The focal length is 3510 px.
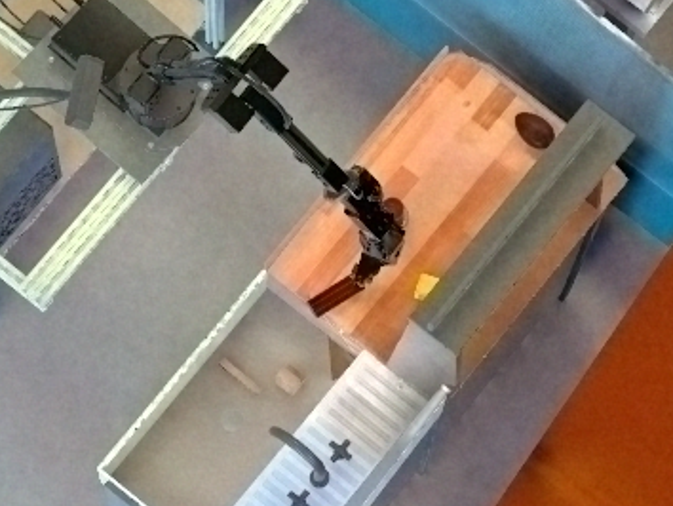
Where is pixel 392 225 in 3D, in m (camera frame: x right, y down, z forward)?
(0.069, -0.034, 4.329)

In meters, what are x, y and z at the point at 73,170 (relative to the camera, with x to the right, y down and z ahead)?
(-0.373, -0.117, 4.979)

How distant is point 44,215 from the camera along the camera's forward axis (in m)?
5.140

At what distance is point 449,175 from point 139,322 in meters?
0.689

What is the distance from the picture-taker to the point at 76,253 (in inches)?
177.90

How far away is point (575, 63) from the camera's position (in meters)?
4.608

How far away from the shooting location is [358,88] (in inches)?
204.54

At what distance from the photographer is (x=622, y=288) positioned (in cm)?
513.7

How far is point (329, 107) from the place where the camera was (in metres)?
5.188

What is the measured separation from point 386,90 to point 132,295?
486mm

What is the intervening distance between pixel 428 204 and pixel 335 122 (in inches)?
23.87

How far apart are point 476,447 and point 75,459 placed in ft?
1.896

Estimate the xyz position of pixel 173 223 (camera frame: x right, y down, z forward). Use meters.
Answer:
(-0.238, -0.043, 5.142)

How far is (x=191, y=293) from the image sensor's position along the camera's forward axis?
512.0 cm

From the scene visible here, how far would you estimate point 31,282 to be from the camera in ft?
14.792

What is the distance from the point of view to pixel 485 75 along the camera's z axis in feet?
15.238

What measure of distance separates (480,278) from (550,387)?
91.9cm
